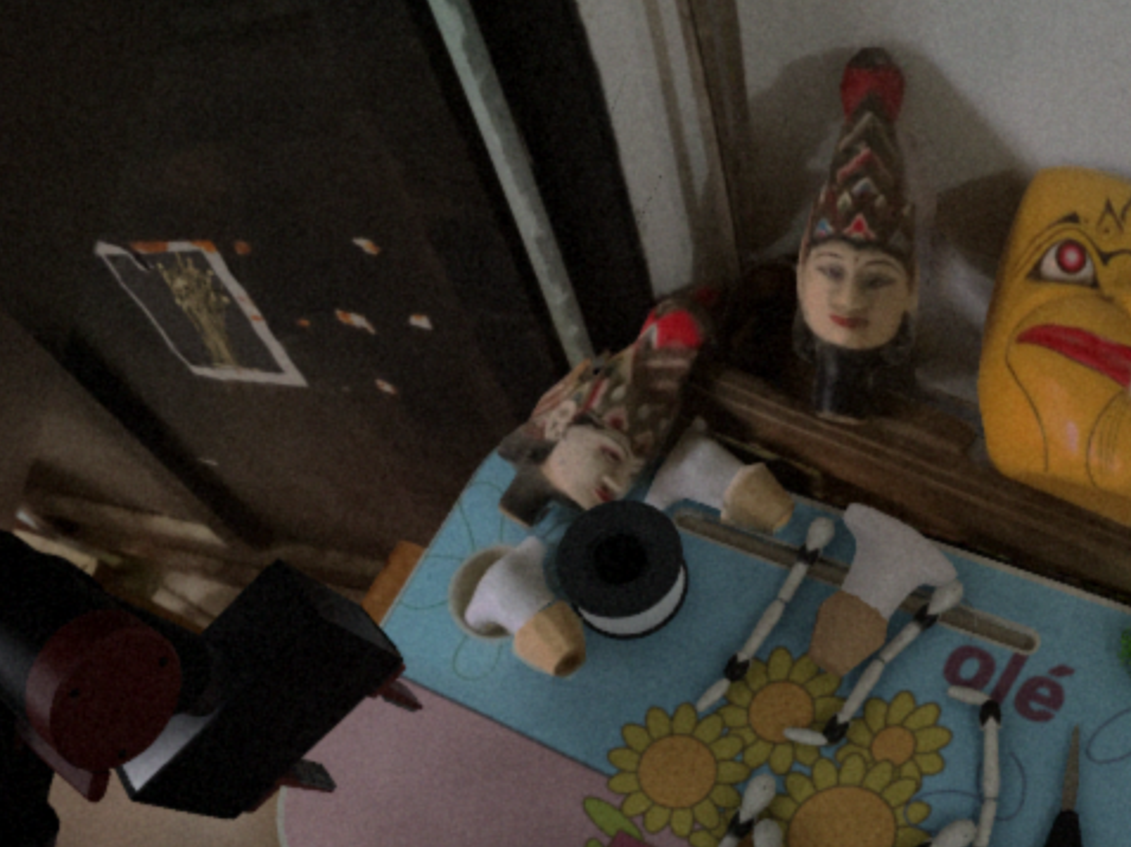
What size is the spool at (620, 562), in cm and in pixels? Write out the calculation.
Actual size ~ 9.6 cm
Endpoints: (607, 502), (637, 638)
Size in the image = sqrt((637 - 607)**2 + (638 - 502)**2) = 139 px
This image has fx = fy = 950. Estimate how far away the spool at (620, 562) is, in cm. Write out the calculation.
Distance from the camera = focal length * actual size / size in the image = 950 * 9.6 / 139 = 65.6 cm
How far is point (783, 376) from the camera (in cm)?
63.0
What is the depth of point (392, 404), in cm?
93.0
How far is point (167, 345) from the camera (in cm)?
92.8
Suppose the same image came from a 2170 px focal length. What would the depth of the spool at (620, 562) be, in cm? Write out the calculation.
Distance from the camera = focal length * actual size / size in the image = 2170 * 9.6 / 139 = 149.9 cm
